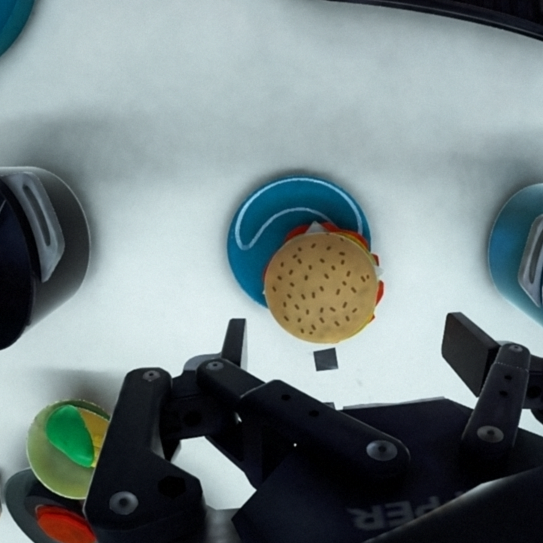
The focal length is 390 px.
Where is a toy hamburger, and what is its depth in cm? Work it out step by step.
Position in the image: (327, 260)
Endpoints: (302, 340), (342, 230)
Size in the image = √((342 − 302)² + (340 − 230)²) = 117 px
True size ≈ 6.8 cm
Depth = focal length × true size / size in the image = 390 × 6.8 / 117 = 22.7 cm
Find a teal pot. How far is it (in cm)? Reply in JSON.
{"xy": [520, 218], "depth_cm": 23.9}
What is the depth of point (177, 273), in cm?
27.5
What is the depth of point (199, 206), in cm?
26.3
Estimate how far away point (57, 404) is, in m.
0.263
